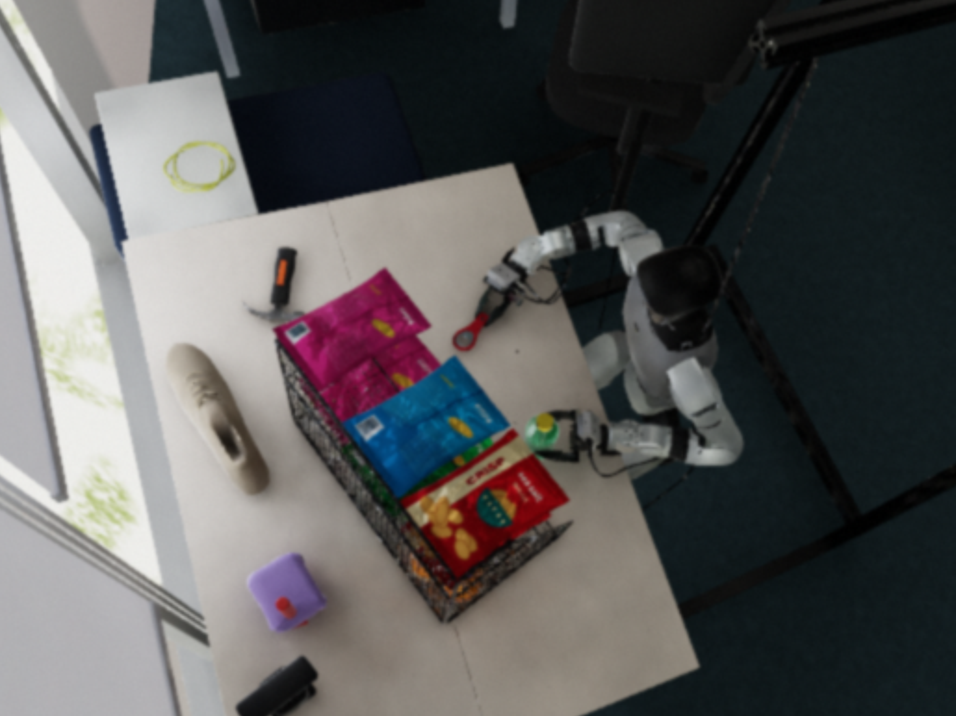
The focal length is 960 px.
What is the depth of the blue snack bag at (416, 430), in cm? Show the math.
Actual size ≈ 20.6 cm
Opposite edges: (371, 459), (482, 388)
Apparent size = √((482 − 371)² + (459 − 388)²) = 132 px
Distance = focal length × actual size / apparent size = 960 × 20.6 / 132 = 149.8 cm
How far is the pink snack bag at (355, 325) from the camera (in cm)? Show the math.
Actual size ≈ 20.9 cm
Opposite edges: (295, 361), (408, 294)
Apparent size = √((408 − 295)² + (361 − 294)²) = 131 px
Distance = focal length × actual size / apparent size = 960 × 20.9 / 131 = 153.2 cm
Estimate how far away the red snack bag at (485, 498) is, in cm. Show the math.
Actual size ≈ 20.6 cm
Opposite edges: (428, 539), (539, 462)
Apparent size = √((539 − 428)² + (539 − 462)²) = 135 px
Distance = focal length × actual size / apparent size = 960 × 20.6 / 135 = 146.5 cm
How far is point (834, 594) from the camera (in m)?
2.720
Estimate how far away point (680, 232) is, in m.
3.102
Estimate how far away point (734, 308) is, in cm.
292.3
